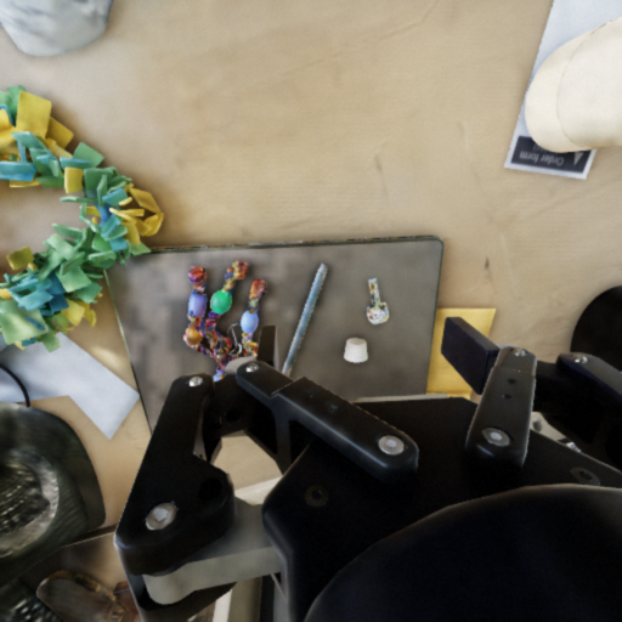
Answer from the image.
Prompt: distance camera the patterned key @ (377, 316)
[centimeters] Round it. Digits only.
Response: 36

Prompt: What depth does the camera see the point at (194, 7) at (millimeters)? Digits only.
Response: 266

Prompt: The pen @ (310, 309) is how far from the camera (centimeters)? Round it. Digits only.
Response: 34

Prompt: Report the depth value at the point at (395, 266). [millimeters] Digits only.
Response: 342

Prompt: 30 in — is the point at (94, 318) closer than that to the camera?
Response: Yep.

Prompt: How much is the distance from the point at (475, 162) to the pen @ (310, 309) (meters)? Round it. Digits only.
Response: 0.23

